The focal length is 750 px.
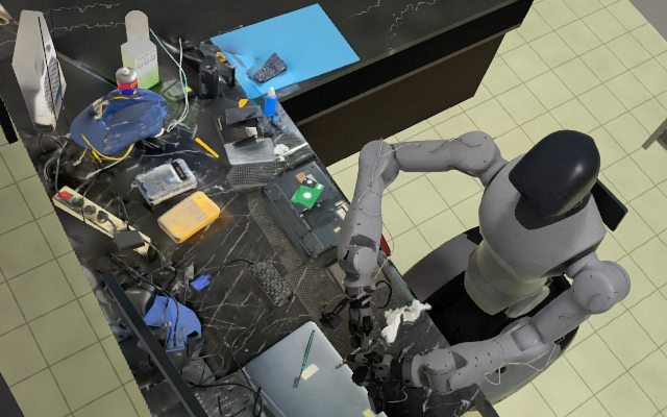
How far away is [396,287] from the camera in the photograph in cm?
233.4

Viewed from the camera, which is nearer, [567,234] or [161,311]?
[567,234]

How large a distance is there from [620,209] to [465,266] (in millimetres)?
1009

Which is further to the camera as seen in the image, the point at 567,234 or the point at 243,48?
the point at 243,48

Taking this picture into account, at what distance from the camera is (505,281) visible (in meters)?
2.215

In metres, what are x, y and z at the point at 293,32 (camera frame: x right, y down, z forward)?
(-0.148, -0.646, 2.770)

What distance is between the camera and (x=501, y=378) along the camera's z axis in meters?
2.746

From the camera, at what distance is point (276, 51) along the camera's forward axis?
2.715 m

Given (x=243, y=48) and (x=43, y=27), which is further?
(x=243, y=48)

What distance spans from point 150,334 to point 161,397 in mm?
362

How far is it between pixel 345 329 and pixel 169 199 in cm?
68.3

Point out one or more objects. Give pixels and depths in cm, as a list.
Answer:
- blue dotted pouch (109, 128): 230.6 cm
- black monitor (167, 391): 206.7 cm
- dark bottle (210, 76): 245.3 cm
- upturned dark laptop (309, 231): 233.3 cm
- yellow case (191, 214): 230.4 cm

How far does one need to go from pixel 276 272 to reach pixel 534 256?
0.767m

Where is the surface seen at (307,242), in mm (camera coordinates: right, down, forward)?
(-78, 104, 2315)

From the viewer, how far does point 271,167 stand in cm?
247.5

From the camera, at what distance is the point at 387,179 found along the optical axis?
7.224 feet

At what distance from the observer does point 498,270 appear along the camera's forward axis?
2193 mm

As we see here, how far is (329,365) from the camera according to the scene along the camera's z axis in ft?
7.065
